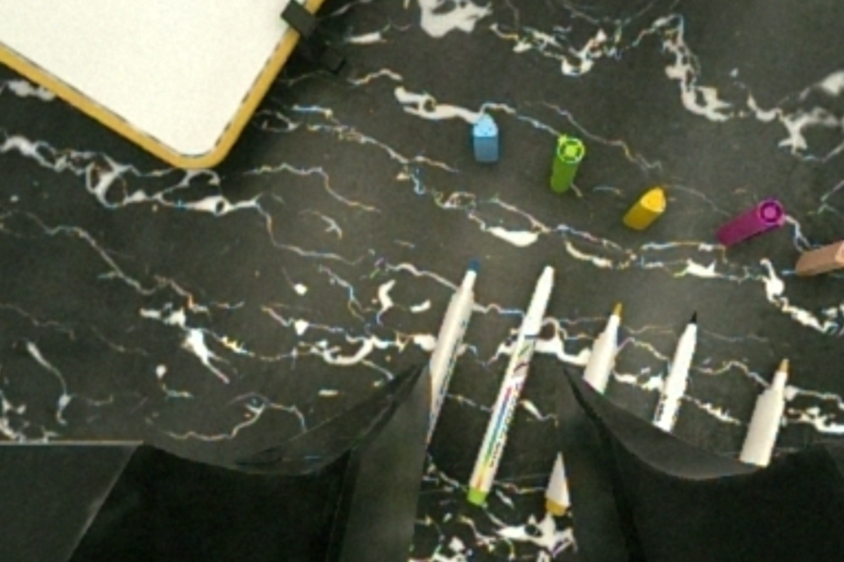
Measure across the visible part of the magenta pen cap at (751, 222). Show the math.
True span ~ 3.7 cm
Edges: (717, 237), (782, 209)
Span in the image = sqrt((782 - 717)**2 + (237 - 209)**2) = 71 px
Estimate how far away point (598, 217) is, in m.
0.26
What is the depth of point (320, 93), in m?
0.27
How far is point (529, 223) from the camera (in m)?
0.26
